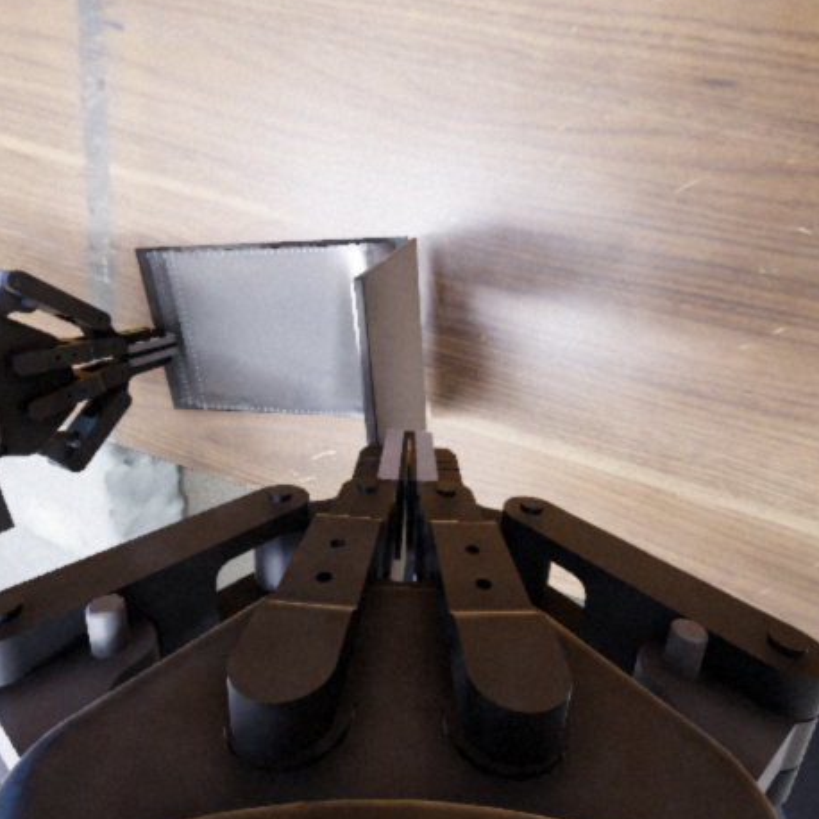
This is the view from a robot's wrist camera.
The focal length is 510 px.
**If I'm the end effector, what's the offset to the point at [194, 320] from my fingertips? Answer in m.**
0.153 left; 0.012 up; 0.223 forward

**alignment move for the point at [68, 356]? Answer in m.**
0.202 left; 0.000 up

**Could you tell me how far to the left or right the dark folding folio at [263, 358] is from the fingers? Answer in m.**
0.103 left

**Please tell me if, in the camera image, the end effector must shift up or down to be aimed at the point at [800, 539].**
down

**what sideways move puts the gripper in line with the point at [800, 539]? Answer in m.**
0.251 right

